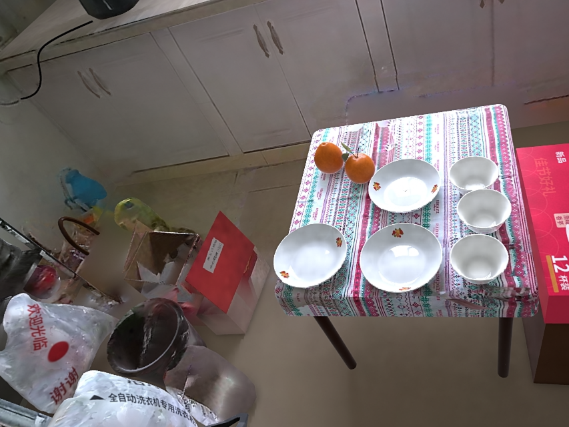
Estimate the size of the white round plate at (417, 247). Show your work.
True size: about 17.7 cm
Edges: (359, 257), (442, 257)
Apparent size = 442 - 359 = 83 px
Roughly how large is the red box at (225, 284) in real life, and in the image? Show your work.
True size: about 33.7 cm
Edges: (206, 324), (248, 239)
Apparent size = sqrt((248 - 206)^2 + (324 - 239)^2) = 95 px
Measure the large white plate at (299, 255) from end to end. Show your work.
True size: about 17.8 cm
Edges: (275, 273), (344, 238)
Apparent size = sqrt((344 - 275)^2 + (273 - 238)^2) = 77 px
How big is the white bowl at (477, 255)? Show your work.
True size: about 10.9 cm
Edges: (460, 238), (497, 276)
Apparent size = sqrt((497 - 460)^2 + (276 - 238)^2) = 53 px
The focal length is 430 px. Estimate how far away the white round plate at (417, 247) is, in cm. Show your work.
Depth = focal length * true size / apparent size = 430 * 17.7 / 83 = 91.7 cm
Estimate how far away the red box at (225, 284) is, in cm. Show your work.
Depth = focal length * true size / apparent size = 430 * 33.7 / 95 = 152.5 cm
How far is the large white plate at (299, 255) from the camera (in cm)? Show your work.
Depth = focal length * true size / apparent size = 430 * 17.8 / 77 = 99.4 cm
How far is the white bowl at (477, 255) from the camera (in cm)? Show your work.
Depth = focal length * true size / apparent size = 430 * 10.9 / 53 = 88.4 cm
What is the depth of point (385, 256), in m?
0.962
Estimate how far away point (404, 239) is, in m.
0.974
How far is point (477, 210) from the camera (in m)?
0.965
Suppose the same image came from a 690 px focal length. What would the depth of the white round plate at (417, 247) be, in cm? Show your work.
Depth = focal length * true size / apparent size = 690 * 17.7 / 83 = 147.1 cm
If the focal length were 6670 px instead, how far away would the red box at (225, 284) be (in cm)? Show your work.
Depth = focal length * true size / apparent size = 6670 * 33.7 / 95 = 2366.1 cm
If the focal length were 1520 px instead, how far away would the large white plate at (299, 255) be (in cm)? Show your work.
Depth = focal length * true size / apparent size = 1520 * 17.8 / 77 = 351.4 cm
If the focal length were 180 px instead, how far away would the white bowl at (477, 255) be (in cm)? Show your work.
Depth = focal length * true size / apparent size = 180 * 10.9 / 53 = 37.0 cm
